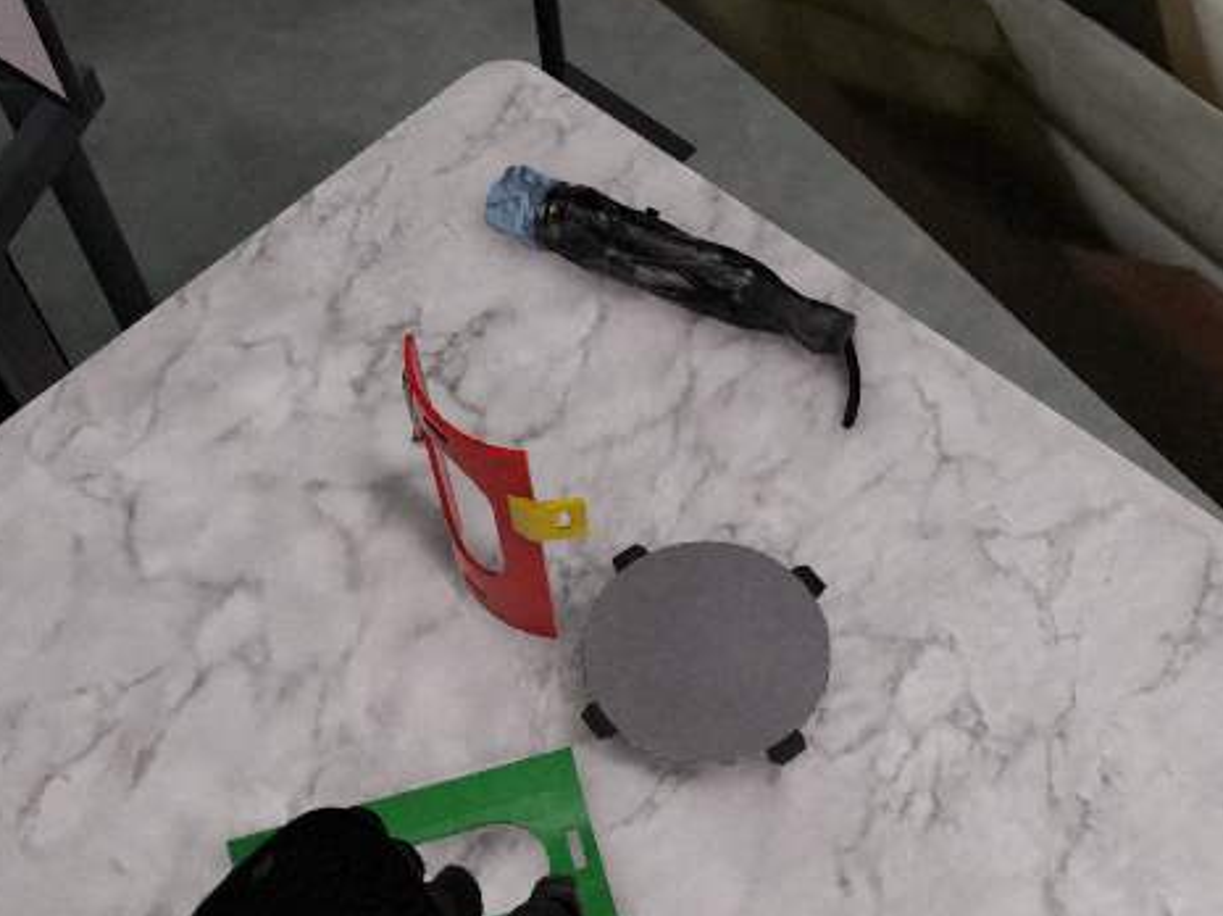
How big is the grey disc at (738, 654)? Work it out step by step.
Physical span ≈ 13.1 cm
Edges: (581, 654), (831, 654)
Apparent span = 831 − 581 = 250 px
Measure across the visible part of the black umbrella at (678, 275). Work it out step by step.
Physical span ≈ 26.6 cm
Edges: (502, 176), (860, 377)
Apparent span = √((860 − 502)² + (377 − 176)²) = 411 px
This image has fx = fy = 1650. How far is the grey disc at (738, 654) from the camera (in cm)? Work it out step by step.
Depth = focal length × physical span ÷ apparent span = 1650 × 13.1 ÷ 250 = 86.5 cm
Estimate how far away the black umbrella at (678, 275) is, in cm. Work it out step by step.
Depth = focal length × physical span ÷ apparent span = 1650 × 26.6 ÷ 411 = 106.8 cm
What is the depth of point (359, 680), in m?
0.932
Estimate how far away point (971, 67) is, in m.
1.283
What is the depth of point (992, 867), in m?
0.847
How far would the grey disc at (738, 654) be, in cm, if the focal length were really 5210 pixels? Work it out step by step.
Depth = focal length × physical span ÷ apparent span = 5210 × 13.1 ÷ 250 = 273.0 cm
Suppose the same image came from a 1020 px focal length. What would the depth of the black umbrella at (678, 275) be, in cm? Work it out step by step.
Depth = focal length × physical span ÷ apparent span = 1020 × 26.6 ÷ 411 = 66.0 cm
